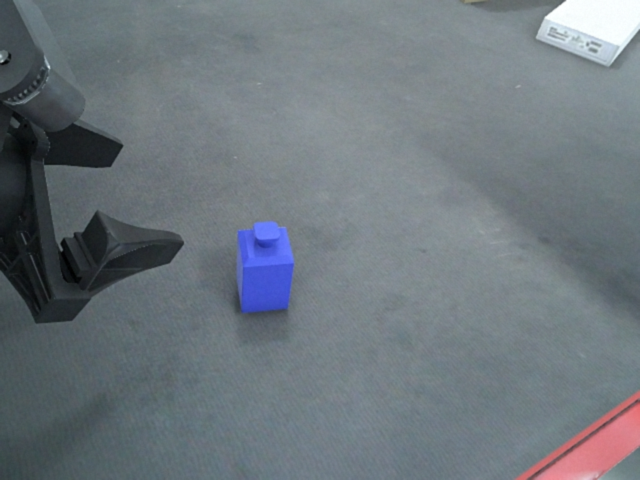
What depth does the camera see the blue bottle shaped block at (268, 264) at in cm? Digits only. 46.7
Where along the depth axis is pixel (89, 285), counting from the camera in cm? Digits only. 27.4
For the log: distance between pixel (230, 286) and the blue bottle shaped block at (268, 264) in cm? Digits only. 8.4
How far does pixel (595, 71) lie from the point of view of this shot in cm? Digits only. 99.2
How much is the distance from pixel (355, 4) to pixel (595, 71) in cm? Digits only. 47.8
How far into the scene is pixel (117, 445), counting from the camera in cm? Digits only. 41.2
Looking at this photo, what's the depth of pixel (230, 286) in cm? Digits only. 53.3
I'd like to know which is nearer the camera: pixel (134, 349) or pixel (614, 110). pixel (134, 349)
